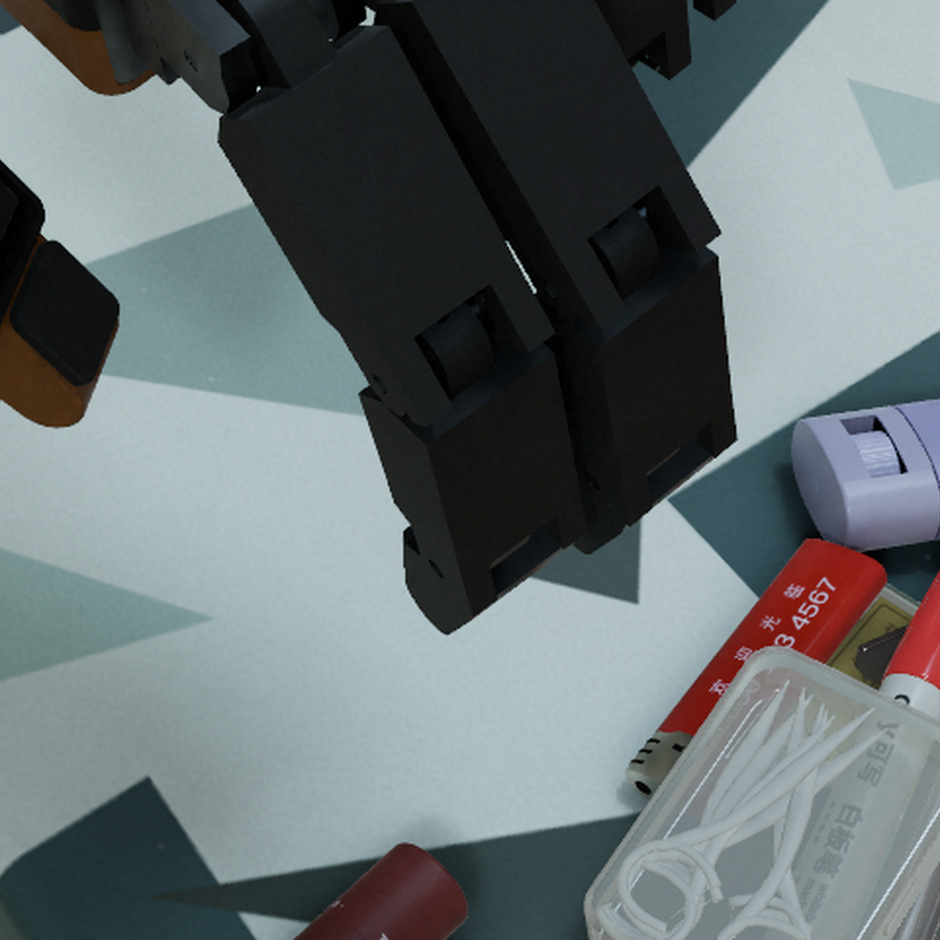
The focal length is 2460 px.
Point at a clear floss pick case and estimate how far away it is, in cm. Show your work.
Pixel: (751, 799)
Edges: (670, 769), (906, 916)
Size in pixels = √((906 − 670)² + (916 − 769)²) = 278 px
Physical size ≈ 5.8 cm
Depth = focal length × physical size / size in pixels = 2460 × 5.8 / 278 = 51.3 cm
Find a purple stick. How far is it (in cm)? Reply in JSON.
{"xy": [880, 480], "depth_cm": 60.3}
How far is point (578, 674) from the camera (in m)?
0.60
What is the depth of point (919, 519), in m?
0.60
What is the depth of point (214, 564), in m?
0.62
